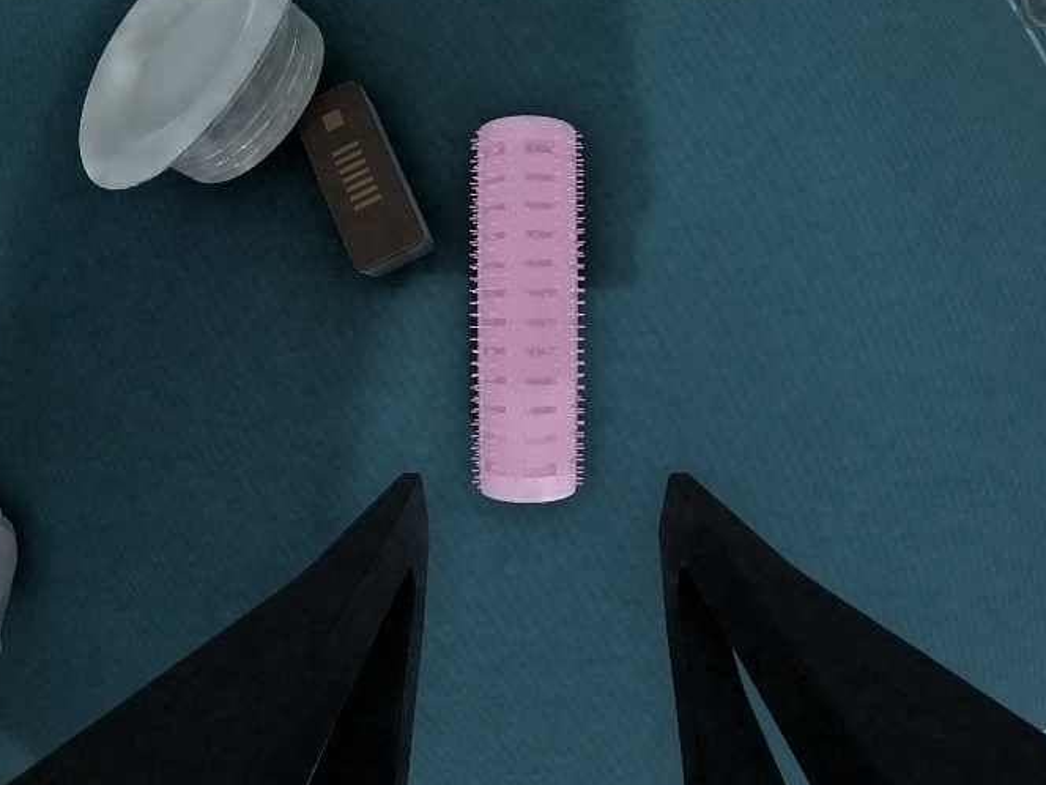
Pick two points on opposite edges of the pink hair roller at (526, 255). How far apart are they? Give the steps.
Real size ≈ 7.6 cm
Edge pixels: (526, 115), (526, 502)
Size in pixels = 502 − 115 = 387 px
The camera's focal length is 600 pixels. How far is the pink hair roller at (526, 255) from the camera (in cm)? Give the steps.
Distance = focal length × real size / size in pixels = 600 × 7.6 / 387 = 11.8 cm
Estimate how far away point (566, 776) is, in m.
0.150
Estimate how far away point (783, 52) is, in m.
0.122
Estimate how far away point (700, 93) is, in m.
0.125
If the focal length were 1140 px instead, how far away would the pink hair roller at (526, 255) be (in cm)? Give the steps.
Distance = focal length × real size / size in pixels = 1140 × 7.6 / 387 = 22.4 cm
